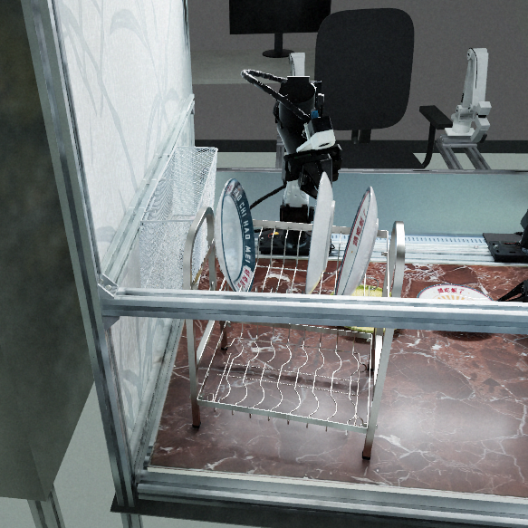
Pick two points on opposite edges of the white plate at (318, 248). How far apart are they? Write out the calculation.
Real size ≈ 17.1 cm
Edges: (313, 289), (329, 180)
Size in the image = sqrt((329 - 313)^2 + (289 - 180)^2) = 110 px
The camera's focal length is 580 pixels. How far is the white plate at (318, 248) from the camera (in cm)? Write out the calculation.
Distance from the camera = focal length * real size / size in the image = 580 * 17.1 / 110 = 90.2 cm
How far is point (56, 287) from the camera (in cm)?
108.6
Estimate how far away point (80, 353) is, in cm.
122.7
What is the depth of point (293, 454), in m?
1.043
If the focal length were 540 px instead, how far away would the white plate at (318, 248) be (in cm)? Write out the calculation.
Distance from the camera = focal length * real size / size in the image = 540 * 17.1 / 110 = 83.9 cm
